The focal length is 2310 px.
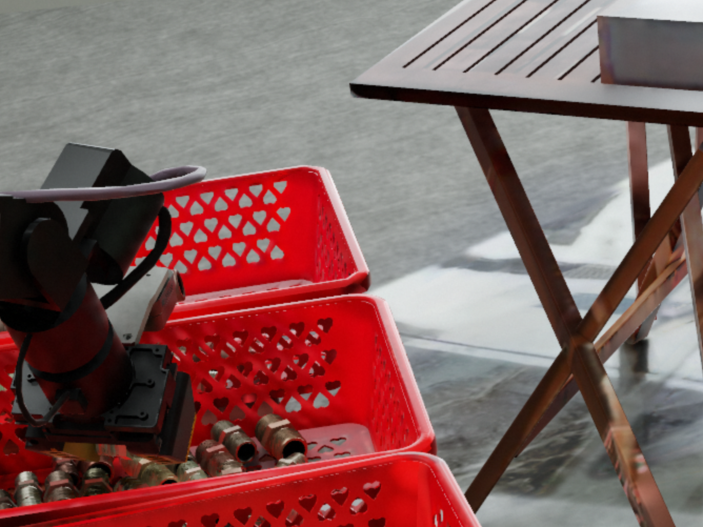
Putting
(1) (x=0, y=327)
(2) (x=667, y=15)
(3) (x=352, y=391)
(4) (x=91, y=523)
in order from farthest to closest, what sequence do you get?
1. (2) (x=667, y=15)
2. (1) (x=0, y=327)
3. (3) (x=352, y=391)
4. (4) (x=91, y=523)

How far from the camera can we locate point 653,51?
2.249 meters

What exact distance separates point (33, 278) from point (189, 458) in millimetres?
287

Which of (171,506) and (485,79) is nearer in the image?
(171,506)

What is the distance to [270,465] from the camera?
1.570 meters

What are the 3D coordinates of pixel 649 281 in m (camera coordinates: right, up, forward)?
(0.370, -0.022, 2.861)

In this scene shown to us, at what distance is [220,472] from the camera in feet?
5.002

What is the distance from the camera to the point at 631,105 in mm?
2228

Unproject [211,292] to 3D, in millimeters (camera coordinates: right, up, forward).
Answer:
(-112, -23, 1843)

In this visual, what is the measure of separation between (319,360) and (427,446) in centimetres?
22.8

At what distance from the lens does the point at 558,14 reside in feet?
8.230

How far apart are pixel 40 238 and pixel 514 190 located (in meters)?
1.158

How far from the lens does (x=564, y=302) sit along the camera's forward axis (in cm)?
236.1

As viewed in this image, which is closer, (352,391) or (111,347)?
(111,347)

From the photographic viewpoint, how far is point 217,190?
5.982 feet

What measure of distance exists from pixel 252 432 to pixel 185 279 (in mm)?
261

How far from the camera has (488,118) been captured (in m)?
2.441
